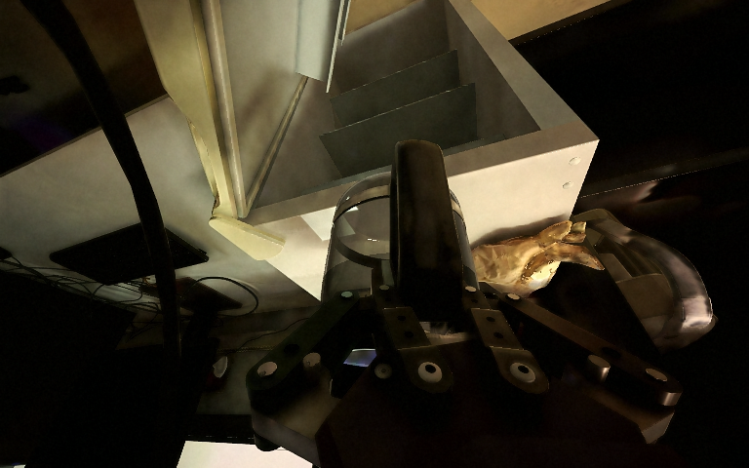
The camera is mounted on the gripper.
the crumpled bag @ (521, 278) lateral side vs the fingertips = Right.
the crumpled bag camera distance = 356 millimetres.
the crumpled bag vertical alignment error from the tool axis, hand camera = Down by 91 millimetres.
